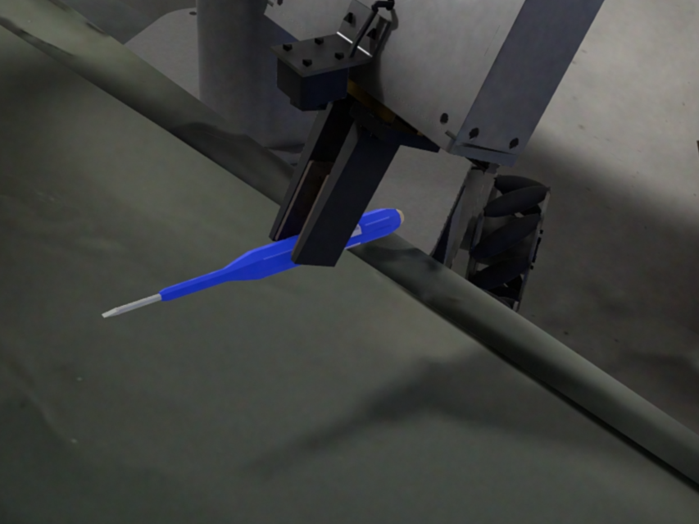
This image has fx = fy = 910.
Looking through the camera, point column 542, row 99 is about 37.1 cm away.
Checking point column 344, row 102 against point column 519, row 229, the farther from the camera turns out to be point column 519, row 229.
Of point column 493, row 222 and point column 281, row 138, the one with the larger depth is point column 493, row 222.
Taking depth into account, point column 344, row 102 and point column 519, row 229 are 75.7 cm apart.
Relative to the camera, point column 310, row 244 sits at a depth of 43.1 cm.
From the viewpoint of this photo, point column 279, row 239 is 44.6 cm away.
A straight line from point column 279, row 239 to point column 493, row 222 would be 80.0 cm long.
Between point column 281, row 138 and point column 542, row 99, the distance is 64.3 cm.
